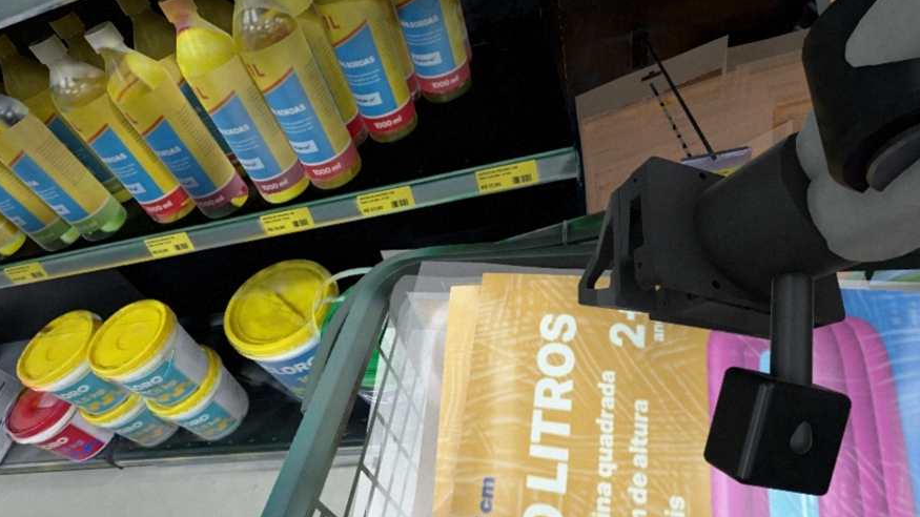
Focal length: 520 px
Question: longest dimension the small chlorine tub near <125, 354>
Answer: 25.2 cm

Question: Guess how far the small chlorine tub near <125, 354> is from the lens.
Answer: 108.3 cm

